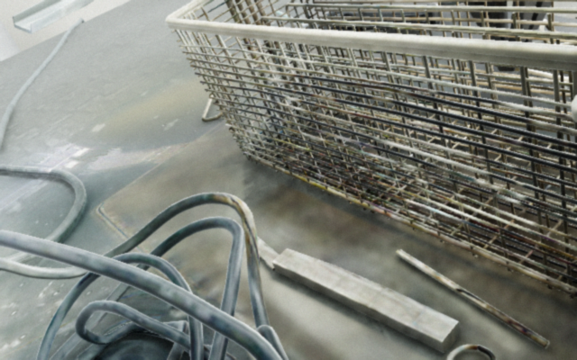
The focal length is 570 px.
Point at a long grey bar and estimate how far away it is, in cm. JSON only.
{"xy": [401, 319], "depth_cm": 31.8}
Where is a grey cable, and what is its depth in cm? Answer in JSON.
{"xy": [67, 175], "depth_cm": 65.3}
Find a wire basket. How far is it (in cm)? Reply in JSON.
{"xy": [420, 48], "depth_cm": 25.9}
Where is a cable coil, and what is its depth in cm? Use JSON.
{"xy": [112, 266], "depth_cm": 24.7}
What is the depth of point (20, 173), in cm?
73.1
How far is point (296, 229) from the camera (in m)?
0.437
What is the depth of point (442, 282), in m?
0.339
